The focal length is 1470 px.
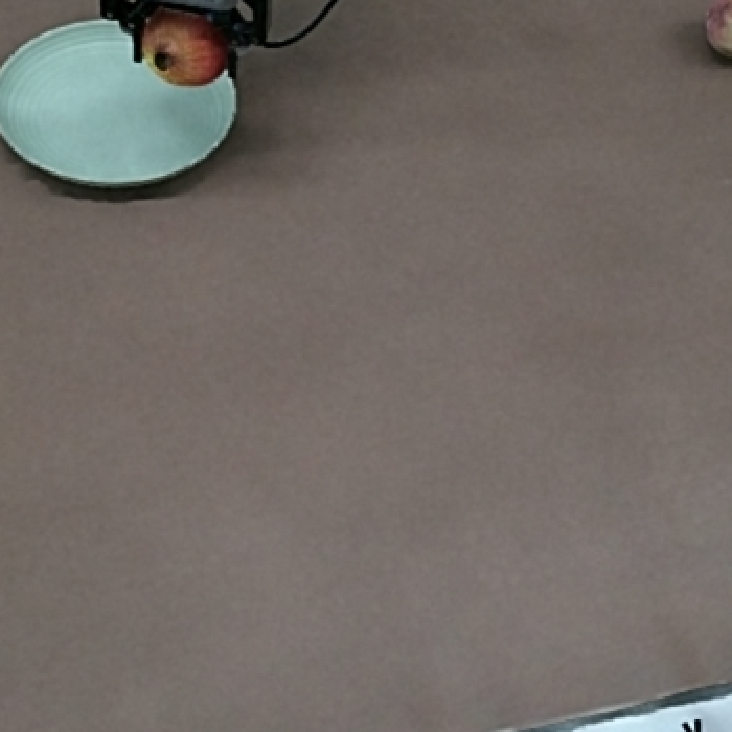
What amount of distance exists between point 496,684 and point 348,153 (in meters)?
0.555

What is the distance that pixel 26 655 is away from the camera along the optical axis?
3.483 ft

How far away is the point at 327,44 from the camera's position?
1503mm

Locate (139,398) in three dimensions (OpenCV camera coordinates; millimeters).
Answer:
(-185, 26, 1208)

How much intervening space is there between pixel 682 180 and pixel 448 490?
0.448m

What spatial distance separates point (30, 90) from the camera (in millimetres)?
1403

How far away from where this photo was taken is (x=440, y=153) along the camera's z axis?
142.1 cm

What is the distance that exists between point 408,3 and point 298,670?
78.3 centimetres

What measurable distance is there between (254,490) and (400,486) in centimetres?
11.7

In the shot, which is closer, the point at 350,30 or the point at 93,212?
the point at 93,212

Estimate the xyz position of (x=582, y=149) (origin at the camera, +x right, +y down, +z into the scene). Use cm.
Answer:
(21.4, -21.4, 144.5)

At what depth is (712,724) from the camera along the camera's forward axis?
3.591 feet

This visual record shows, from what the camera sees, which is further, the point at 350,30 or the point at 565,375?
the point at 350,30

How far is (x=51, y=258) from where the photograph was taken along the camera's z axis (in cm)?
129.0

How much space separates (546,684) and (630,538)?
0.150 meters

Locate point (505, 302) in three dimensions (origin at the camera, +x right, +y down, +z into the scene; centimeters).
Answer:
(12.4, -5.7, 131.2)

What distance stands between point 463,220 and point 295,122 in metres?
0.198

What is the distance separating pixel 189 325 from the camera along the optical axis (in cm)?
125.9

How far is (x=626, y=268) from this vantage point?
53.22 inches

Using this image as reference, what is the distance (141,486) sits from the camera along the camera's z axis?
3.795ft
